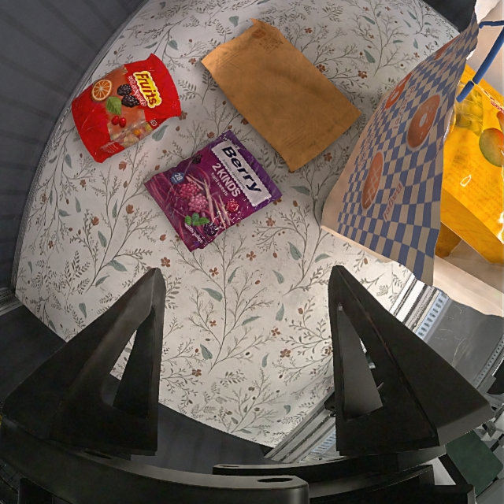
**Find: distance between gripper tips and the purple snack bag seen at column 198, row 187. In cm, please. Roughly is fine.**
26 centimetres

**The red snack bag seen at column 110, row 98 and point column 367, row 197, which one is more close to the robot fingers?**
Point column 367, row 197

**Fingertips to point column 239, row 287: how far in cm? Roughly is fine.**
29 centimetres

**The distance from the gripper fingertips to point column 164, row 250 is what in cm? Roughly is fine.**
31 centimetres

